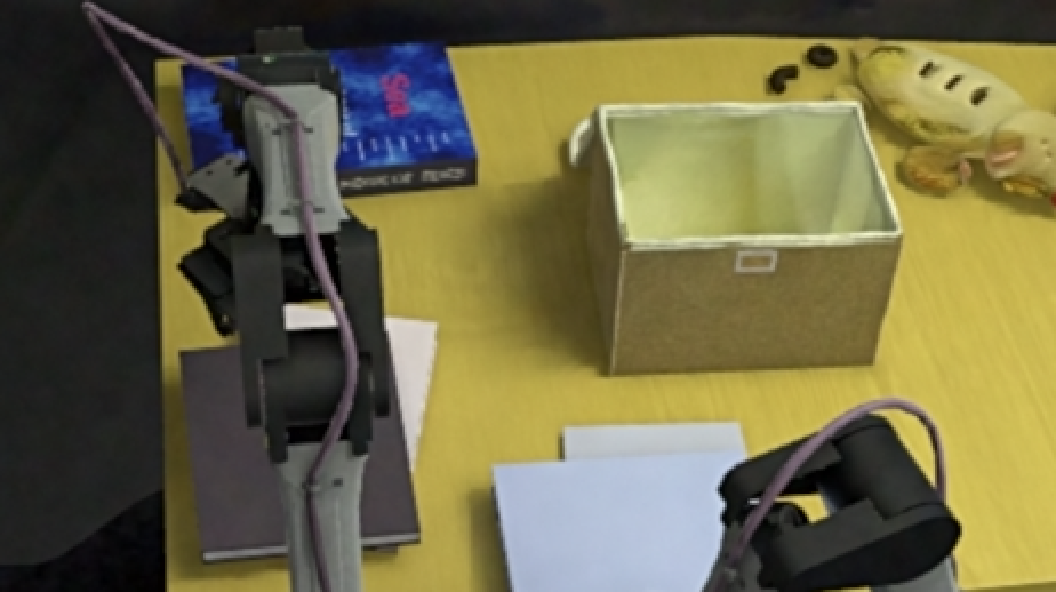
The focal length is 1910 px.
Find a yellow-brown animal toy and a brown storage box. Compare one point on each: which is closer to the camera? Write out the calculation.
Yellow-brown animal toy: pixel (917, 104), depth ≈ 202.6 cm
Brown storage box: pixel (753, 284), depth ≈ 172.1 cm
Compare the depths: 172.1 < 202.6
Closer: brown storage box
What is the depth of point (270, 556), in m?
1.560
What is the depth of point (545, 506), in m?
1.613
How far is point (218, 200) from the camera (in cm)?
148.6
